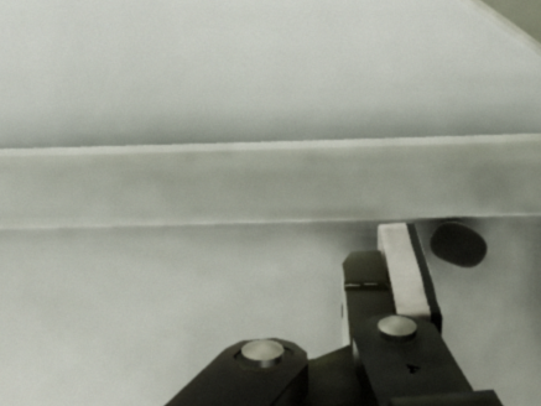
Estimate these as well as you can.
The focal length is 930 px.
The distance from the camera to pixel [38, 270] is 183 mm.
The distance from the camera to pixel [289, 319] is 186 mm.
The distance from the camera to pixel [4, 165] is 147 mm.
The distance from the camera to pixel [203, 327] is 187 mm.
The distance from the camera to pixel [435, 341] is 123 mm.
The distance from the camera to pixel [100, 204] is 149 mm.
